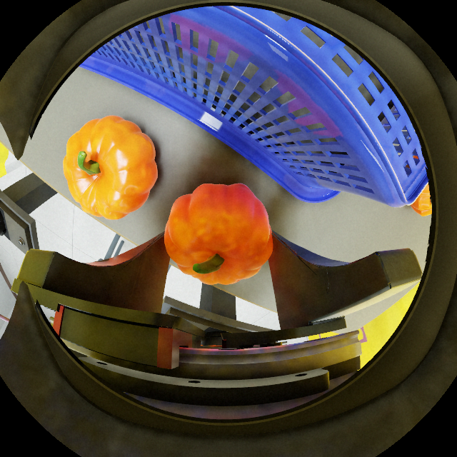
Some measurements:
the orange pumpkin at pixel x=219, y=226 grasp width:
2.8 in
more distant: the orange pumpkin at pixel x=219, y=226 or the blue plastic basket:
the orange pumpkin
